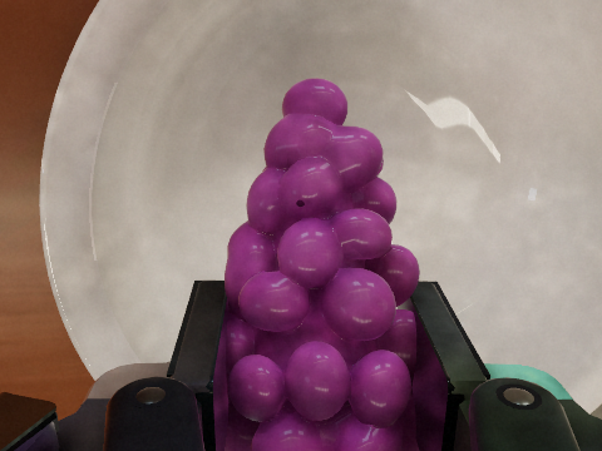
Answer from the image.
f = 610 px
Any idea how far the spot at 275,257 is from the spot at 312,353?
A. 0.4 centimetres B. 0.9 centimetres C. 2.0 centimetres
C
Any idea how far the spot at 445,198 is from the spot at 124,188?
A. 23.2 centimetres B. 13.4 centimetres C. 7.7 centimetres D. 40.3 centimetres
B
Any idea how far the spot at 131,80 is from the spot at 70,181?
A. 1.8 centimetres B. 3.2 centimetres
B
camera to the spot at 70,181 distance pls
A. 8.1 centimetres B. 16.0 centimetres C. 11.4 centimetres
B
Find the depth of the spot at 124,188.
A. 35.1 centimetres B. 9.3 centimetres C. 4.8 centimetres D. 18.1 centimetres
D
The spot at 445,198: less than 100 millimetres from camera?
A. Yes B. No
B
